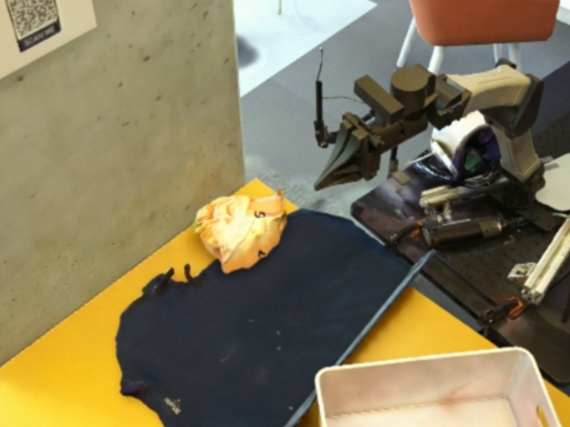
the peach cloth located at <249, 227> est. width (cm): 19
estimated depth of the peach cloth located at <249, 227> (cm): 173
